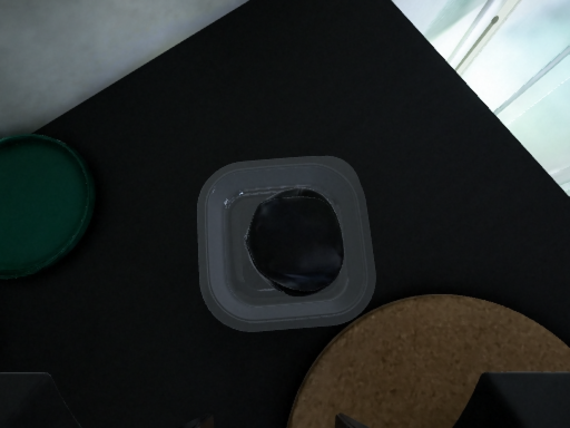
(1) Depth of the spot at pixel x=69, y=240 from the viewer in metres? Just the number.
Solution: 0.225
(2) dist the spot at pixel x=69, y=240 to the spot at pixel x=129, y=337 in metres? Just the number.
Solution: 0.070
(3) How far away from the viewer does the spot at pixel x=487, y=284 sit in metres? Just the number.
Solution: 0.219
(4) What's the camera's distance to the spot at pixel x=331, y=232 in metres? Just the number.
Solution: 0.184
(5) What is the true 3D distance from the spot at pixel x=248, y=354 to the spot at pixel x=331, y=232 in metres? Just the number.
Solution: 0.089
